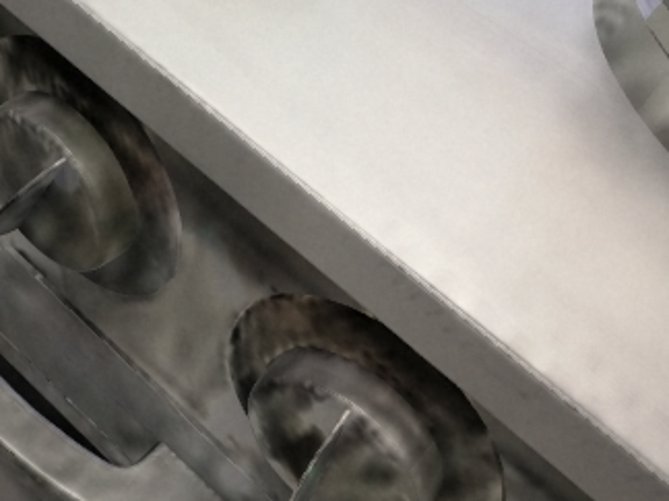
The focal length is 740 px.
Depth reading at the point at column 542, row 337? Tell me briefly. Its depth is about 10.5 cm.
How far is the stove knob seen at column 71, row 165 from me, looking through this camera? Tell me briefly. Depth: 13.2 cm.
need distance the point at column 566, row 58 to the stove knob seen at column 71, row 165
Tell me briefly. Estimated: 10.0 cm.
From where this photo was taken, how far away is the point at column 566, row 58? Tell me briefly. The point at column 566, row 58 sits about 15.3 cm away.
